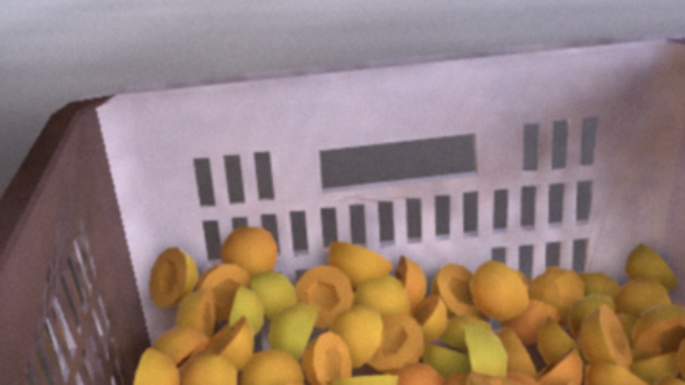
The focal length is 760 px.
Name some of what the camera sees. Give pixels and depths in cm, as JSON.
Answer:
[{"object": "plastic basket", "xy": [668, 148], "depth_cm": 44.1}]

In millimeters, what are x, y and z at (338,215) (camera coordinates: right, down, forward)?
(-2, 13, 433)

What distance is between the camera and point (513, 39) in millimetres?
1436

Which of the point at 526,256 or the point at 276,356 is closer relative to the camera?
the point at 276,356

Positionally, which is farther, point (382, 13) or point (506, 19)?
point (382, 13)

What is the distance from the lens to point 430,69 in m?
0.41

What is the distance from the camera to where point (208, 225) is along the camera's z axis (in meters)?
0.84

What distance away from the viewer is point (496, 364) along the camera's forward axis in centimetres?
37.1

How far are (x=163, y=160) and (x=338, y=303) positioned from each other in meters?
0.12

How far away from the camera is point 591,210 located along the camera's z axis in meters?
0.46

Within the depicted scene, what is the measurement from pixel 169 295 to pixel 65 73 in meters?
1.20

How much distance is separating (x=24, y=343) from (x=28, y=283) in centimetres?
2.3

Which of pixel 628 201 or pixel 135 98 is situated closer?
pixel 135 98

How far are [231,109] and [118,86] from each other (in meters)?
1.04

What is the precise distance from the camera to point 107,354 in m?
0.36

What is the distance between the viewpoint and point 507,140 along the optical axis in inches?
17.00

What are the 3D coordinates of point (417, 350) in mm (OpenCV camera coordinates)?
(38, 81, 391)

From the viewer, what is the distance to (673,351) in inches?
15.93
